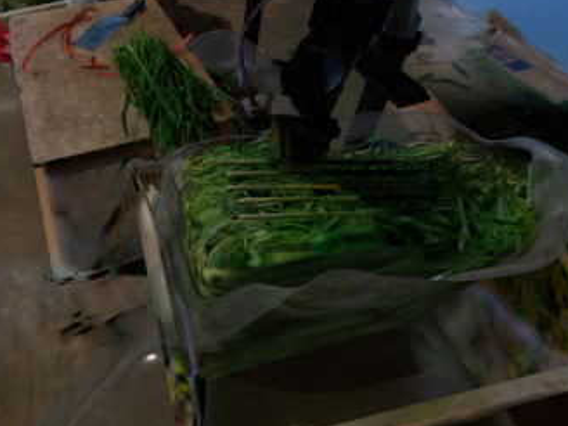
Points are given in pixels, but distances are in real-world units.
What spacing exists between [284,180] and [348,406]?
0.54m

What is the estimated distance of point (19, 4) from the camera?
1.15 m

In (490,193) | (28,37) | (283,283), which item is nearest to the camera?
(283,283)

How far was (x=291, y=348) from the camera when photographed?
0.98 m

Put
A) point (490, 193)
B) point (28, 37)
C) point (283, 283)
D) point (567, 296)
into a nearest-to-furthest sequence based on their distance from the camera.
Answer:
1. point (283, 283)
2. point (490, 193)
3. point (567, 296)
4. point (28, 37)

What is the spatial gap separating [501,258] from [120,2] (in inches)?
42.44

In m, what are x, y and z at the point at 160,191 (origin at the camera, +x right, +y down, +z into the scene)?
(-0.239, -0.044, 0.832)

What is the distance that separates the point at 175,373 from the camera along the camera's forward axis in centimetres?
64.7

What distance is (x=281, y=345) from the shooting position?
3.025ft

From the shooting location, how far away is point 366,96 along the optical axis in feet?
3.71

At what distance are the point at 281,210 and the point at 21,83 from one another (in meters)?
0.67

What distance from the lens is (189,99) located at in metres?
0.86

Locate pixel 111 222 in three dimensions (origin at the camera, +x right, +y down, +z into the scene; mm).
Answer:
(-400, 19, 997)

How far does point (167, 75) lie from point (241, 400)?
0.69 metres

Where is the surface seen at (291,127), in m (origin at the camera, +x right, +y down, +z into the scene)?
(0.002, -0.122, 0.633)

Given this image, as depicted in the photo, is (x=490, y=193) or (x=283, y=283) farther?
(x=490, y=193)

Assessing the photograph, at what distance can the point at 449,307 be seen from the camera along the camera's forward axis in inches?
45.71

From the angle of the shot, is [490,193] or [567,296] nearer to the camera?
[490,193]

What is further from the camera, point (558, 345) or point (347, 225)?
point (558, 345)

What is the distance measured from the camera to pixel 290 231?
0.68m

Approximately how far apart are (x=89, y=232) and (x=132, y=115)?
294 mm

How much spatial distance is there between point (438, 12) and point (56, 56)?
65.93 inches

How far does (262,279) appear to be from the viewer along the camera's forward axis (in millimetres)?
656
